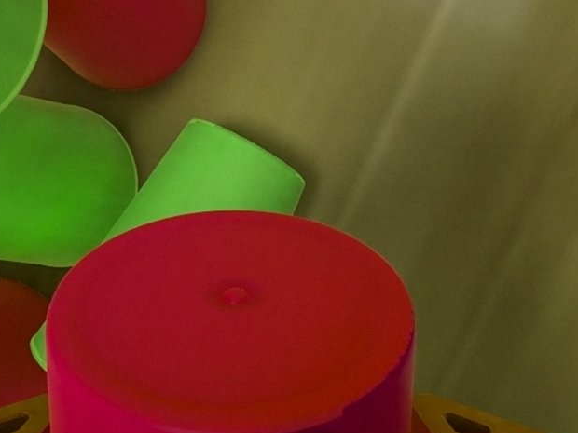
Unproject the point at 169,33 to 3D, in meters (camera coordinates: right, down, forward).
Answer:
(-0.040, -0.060, 0.196)

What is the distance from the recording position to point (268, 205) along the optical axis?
0.17m

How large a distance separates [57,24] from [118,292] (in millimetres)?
125

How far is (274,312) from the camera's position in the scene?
6.5 cm

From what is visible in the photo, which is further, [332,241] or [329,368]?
[332,241]

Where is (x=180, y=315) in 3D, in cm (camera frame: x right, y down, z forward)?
(-1.2, 1.1, 6.4)

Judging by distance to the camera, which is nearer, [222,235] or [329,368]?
[329,368]

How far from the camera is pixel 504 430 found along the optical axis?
0.08 meters

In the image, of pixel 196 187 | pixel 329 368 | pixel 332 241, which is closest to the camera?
pixel 329 368

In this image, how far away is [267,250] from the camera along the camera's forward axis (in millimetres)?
77

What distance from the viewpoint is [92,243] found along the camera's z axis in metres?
0.20

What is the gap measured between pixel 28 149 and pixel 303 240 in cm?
10.9

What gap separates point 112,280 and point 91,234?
0.14m

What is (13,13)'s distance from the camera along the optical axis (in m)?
0.12

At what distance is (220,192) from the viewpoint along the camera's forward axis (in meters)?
0.17

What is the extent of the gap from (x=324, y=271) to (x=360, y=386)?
2.0 cm

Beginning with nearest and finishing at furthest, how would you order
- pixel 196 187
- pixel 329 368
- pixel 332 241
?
pixel 329 368
pixel 332 241
pixel 196 187

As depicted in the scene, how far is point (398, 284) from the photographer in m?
0.07

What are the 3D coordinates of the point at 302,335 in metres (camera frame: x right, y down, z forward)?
(0.001, 0.013, 0.062)

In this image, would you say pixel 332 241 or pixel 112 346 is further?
pixel 332 241

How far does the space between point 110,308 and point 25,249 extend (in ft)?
0.41

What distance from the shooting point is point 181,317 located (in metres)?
0.06

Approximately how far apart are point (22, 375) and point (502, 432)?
0.16 m
